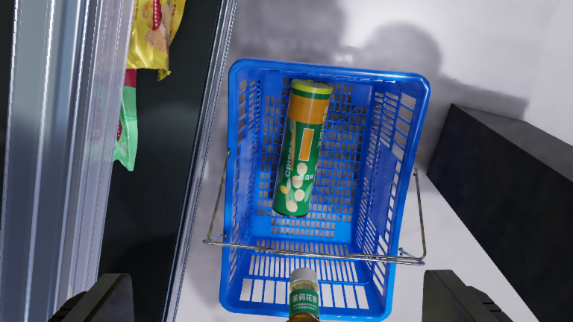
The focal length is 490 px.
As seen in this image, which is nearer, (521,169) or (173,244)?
(521,169)

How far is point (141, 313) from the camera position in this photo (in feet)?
2.555

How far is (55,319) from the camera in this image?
0.120 metres

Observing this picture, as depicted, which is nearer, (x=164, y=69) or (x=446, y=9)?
(x=164, y=69)

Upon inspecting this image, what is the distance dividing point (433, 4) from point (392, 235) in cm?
39.2

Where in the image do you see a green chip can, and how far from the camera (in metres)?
(293, 168), 0.836 metres

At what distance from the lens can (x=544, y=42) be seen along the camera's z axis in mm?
841

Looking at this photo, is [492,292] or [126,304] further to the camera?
[492,292]

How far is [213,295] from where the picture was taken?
3.293 ft

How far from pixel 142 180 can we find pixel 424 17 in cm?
53.1

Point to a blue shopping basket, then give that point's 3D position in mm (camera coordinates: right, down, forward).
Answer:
(380,200), at (155, 65, 811)

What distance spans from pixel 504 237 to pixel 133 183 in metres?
0.503

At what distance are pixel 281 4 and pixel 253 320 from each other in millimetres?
629

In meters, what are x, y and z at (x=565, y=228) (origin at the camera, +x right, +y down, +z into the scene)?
(0.281, 0.068, 0.493)

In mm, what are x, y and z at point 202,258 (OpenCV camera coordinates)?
(-167, 194, 977)

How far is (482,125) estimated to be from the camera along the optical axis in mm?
731

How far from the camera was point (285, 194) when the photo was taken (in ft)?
2.799

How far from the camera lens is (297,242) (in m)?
0.946

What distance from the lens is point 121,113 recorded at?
0.670m
